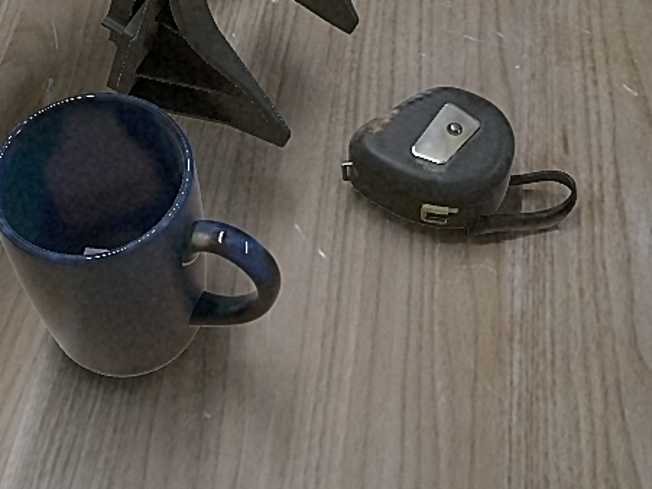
<question>Depth comparison between the dark blue cup at x=125, y=307 and the black tape measure at x=463, y=167: which is farther?</question>
<answer>black tape measure</answer>
<question>Find the bigger object: the black tape measure at x=463, y=167 or the dark blue cup at x=125, y=307.</question>
<answer>dark blue cup</answer>
<question>The black tape measure at x=463, y=167 is how far from the dark blue cup at x=125, y=307, in mm? Number only.</question>
<answer>170</answer>
<question>Before the grasp: does the dark blue cup at x=125, y=307 fit within a 200 mm grip aperture? Answer yes or no.</question>
<answer>Yes</answer>
<question>Grasp planning: width of the black tape measure at x=463, y=167, in mm? Number only.</question>
<answer>63</answer>
